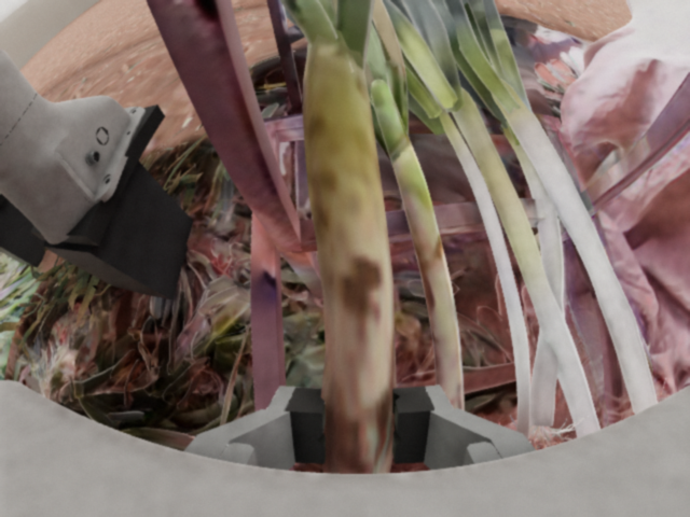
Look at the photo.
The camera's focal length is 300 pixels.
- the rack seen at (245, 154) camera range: 4.9 inches
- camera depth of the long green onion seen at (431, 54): 9.4 inches
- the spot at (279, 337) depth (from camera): 8.7 inches
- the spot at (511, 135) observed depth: 10.1 inches
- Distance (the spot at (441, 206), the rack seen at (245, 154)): 6.6 inches
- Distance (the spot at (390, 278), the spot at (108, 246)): 14.3 inches
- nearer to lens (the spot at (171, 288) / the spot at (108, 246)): The spot at (108, 246)
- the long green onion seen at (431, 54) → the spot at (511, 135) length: 4.5 inches
